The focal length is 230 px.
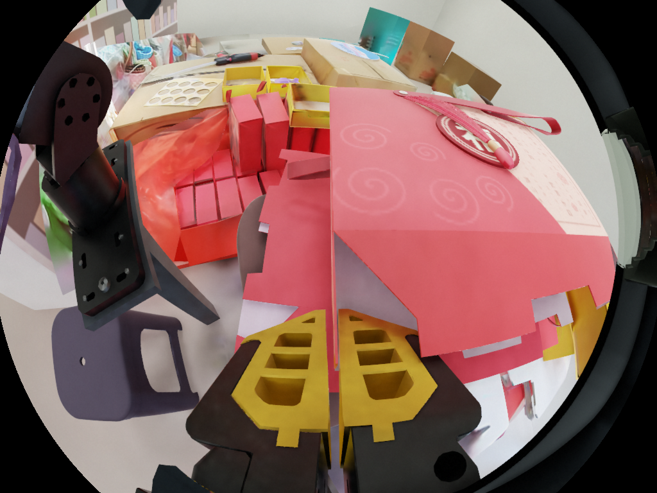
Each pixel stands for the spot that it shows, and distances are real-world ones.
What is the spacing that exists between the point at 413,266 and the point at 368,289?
5.6 cm

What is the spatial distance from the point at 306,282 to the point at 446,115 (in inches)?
5.47

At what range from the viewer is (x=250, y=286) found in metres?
0.144

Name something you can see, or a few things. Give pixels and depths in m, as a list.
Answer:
- red box [240,122]: 0.431 m
- cream insert tray [188,95]: 0.507 m
- red gift bag [460,188]: 0.078 m

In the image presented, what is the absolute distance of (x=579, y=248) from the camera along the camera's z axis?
6.2cm

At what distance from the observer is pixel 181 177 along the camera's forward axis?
49.9cm

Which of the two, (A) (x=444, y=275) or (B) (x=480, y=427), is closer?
(A) (x=444, y=275)

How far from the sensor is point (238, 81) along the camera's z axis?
22.95 inches

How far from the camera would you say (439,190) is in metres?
0.077

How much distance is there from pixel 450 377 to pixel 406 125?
0.369ft

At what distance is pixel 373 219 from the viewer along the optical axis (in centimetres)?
7.0

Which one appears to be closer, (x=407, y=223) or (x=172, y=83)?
(x=407, y=223)

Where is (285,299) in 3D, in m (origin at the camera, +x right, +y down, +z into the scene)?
(-0.027, 0.034, 0.144)

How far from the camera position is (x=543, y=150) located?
108mm

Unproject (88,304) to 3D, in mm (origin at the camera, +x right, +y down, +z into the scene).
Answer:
(-178, 43, 101)

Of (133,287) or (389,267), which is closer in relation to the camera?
(389,267)

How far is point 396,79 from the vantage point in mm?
628

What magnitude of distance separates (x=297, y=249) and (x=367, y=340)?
0.105m
